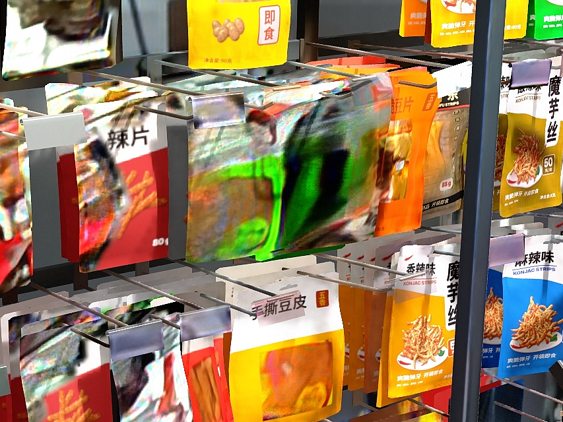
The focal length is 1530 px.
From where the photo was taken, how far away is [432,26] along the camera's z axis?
7.718 feet

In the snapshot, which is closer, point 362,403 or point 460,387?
point 460,387

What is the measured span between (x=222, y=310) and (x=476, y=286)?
0.422 meters

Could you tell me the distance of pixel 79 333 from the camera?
6.803 feet

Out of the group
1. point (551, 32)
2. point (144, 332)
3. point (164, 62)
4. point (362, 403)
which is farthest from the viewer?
point (362, 403)

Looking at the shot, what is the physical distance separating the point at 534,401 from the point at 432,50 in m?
0.830

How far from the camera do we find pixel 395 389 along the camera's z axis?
2.515m

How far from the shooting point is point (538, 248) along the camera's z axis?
2572 mm

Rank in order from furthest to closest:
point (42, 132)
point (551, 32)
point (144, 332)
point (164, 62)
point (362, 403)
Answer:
point (362, 403) → point (551, 32) → point (164, 62) → point (144, 332) → point (42, 132)

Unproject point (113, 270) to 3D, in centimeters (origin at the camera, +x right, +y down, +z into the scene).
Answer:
(-25.7, 9.0, 234.0)

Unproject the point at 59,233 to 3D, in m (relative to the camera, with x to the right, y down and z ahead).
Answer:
(-0.331, 0.034, 2.287)

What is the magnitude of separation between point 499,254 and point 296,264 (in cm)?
32.0

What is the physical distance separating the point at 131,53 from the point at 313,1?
0.337 meters

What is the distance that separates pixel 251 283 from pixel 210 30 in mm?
407

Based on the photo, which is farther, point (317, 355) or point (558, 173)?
point (558, 173)

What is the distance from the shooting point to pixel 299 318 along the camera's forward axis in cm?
236.9

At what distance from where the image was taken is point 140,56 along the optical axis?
229.0 cm

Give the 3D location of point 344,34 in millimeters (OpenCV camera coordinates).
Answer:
(105, -293, 2541)

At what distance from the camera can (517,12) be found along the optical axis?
2433 mm

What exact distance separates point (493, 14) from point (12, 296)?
0.803 m

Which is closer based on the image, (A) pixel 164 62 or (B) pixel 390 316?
(A) pixel 164 62

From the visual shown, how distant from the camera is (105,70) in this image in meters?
2.253

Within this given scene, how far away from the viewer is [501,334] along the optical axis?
2.689m
